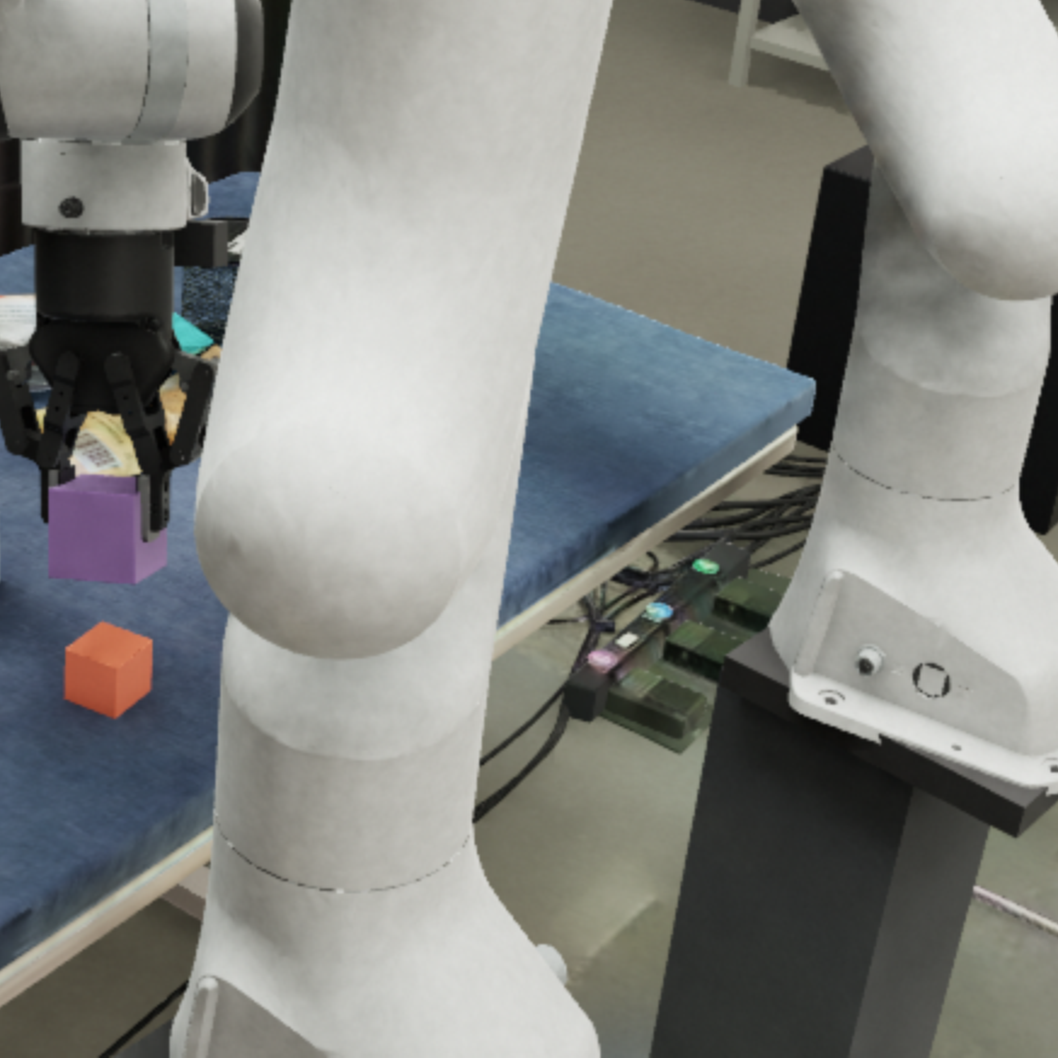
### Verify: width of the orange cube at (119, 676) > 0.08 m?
No

